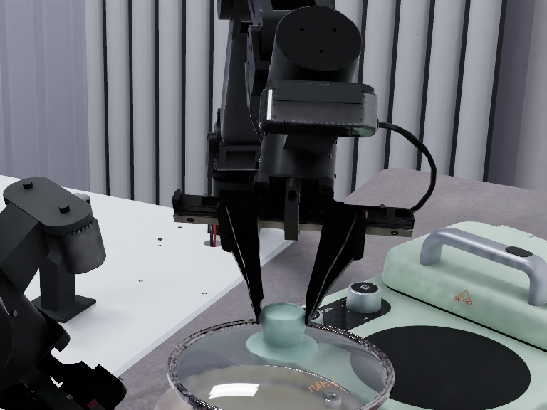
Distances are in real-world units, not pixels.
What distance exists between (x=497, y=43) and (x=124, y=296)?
123.2 centimetres

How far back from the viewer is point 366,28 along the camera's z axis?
7.217ft

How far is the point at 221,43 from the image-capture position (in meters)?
2.350

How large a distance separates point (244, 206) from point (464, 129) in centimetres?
153.3

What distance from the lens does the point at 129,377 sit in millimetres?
952

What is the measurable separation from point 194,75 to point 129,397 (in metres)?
1.564

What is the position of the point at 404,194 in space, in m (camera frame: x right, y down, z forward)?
(0.194, -0.015, 1.494)

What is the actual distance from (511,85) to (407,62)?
0.786ft

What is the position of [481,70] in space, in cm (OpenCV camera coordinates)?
(43.2, -28.1, 210.6)

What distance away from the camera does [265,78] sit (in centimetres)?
79.3

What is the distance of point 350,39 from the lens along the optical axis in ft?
2.345

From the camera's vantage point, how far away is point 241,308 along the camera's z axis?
1.103 meters

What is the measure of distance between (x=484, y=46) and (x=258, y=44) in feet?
4.536

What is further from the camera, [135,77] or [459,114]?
[135,77]

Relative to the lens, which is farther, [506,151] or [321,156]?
[506,151]

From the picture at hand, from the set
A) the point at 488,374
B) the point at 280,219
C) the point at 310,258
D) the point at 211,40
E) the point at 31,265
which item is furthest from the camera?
the point at 211,40

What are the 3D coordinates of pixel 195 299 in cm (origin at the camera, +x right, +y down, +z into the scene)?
(-8.7, 10.5, 112.3)

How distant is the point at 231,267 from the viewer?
1213mm

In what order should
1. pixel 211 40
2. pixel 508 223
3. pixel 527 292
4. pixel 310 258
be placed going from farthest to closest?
pixel 211 40
pixel 508 223
pixel 310 258
pixel 527 292

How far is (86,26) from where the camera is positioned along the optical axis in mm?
2498

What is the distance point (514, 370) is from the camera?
0.871 m

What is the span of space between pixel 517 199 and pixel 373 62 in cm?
78.7

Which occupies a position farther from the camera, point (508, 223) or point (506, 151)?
point (506, 151)
